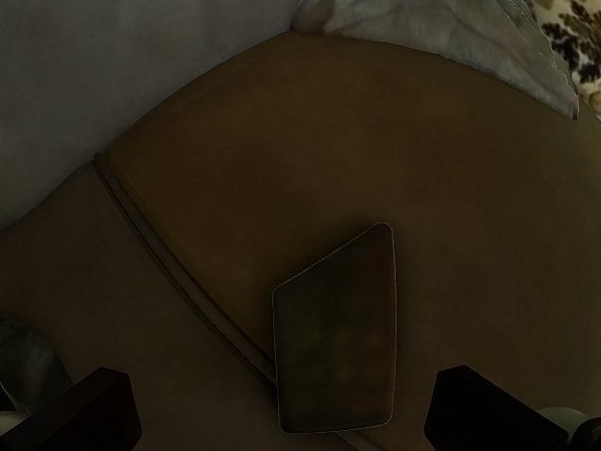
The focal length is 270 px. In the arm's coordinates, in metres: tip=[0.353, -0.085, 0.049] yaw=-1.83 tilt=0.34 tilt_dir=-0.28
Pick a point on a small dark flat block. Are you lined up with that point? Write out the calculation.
Small dark flat block: at (355, 341)
Spot straight below the gripper: (281, 378)
Offset right in the image ~ 0.029 m
Offset up in the image ~ 0.014 m
Image right, in the arm's axes = (cos(yaw), sin(yaw)) = (cos(-1.83), sin(-1.83)) = (-0.256, -0.967)
Image up, in the arm's axes = (-sin(yaw), cos(yaw)) = (0.967, -0.256)
Move = offset right * image right + offset up * image up = 0.029 * (-0.256, -0.967) + 0.014 * (0.967, -0.256) = (0.006, -0.032) m
Target = tip + move = (0.353, -0.085) + (0.006, -0.032) = (0.359, -0.117) m
Distance to move = sqrt(0.006**2 + (-0.032)**2) = 0.033 m
Lined up (within 0.02 m)? 0.033 >= 0.02, so no
